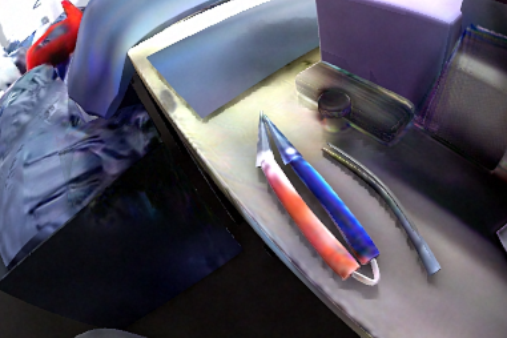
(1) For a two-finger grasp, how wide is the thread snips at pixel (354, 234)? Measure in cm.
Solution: 2.7 cm
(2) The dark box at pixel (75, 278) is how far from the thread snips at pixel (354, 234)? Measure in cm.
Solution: 73.5 cm
